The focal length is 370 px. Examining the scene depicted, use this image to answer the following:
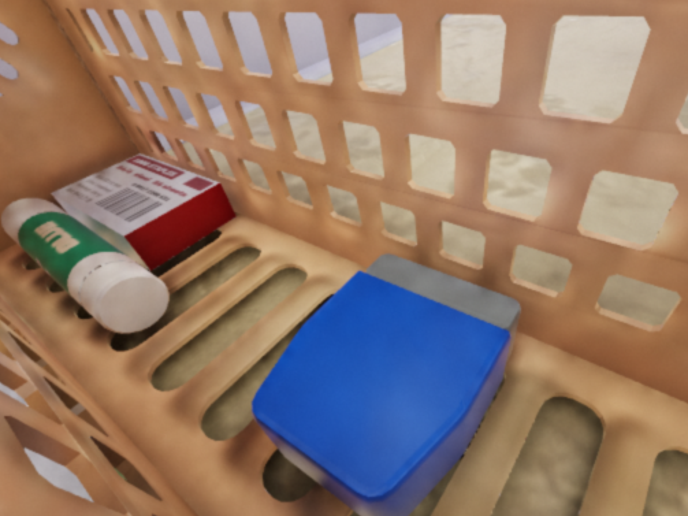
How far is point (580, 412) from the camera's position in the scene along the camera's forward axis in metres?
0.078

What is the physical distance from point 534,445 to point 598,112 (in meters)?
0.205

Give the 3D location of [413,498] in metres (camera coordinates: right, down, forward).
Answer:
(0.013, 0.045, 0.062)

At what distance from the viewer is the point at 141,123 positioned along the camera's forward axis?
0.594ft

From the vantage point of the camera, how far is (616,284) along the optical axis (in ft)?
0.344

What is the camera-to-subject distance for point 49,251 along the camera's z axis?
13.6 centimetres

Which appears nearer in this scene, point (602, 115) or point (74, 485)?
point (74, 485)

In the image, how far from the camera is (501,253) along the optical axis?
83 mm

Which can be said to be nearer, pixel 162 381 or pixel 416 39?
pixel 416 39

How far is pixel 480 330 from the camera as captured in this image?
7.2cm

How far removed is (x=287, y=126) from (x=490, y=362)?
8.5 centimetres

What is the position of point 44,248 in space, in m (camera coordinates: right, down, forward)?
(-0.095, -0.001, 0.139)

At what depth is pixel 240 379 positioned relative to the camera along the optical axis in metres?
0.109

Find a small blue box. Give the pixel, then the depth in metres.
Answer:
[389, 360], 0.072 metres

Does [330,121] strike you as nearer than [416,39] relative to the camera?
No

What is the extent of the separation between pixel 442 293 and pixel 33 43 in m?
0.187

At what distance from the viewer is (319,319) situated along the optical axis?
85 millimetres
